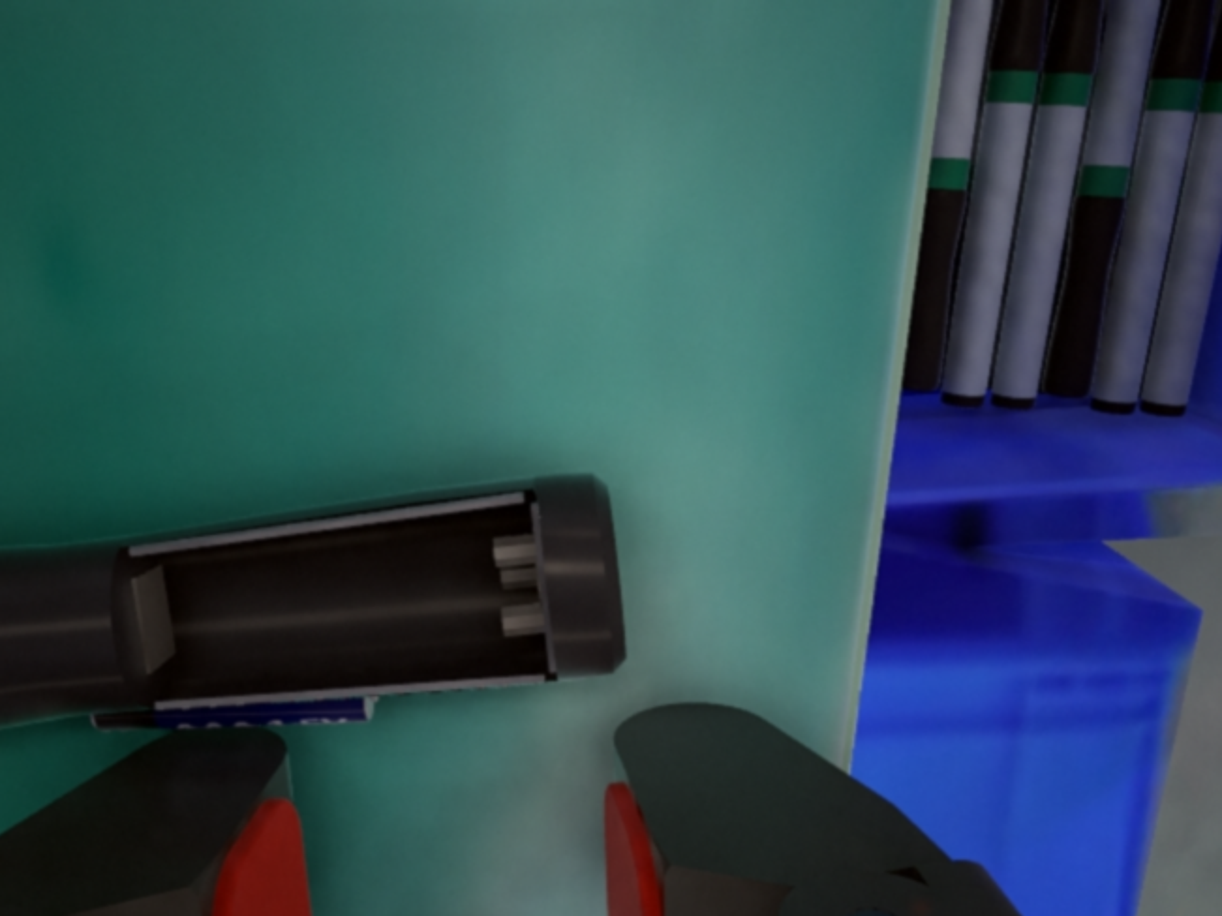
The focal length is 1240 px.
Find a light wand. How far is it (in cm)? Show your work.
Location: (132, 625)
Opposite edges: (199, 523), (218, 705)
Span in the image = sqrt((218 - 199)**2 + (705 - 523)**2) = 183 px
True span ~ 2.6 cm
Depth = focal length * true span / span in the image = 1240 * 2.6 / 183 = 17.6 cm
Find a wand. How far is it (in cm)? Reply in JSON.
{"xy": [1106, 141], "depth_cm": 74.9}
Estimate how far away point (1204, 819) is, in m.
1.068
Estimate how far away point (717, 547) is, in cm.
19.5
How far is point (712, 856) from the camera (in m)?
0.158
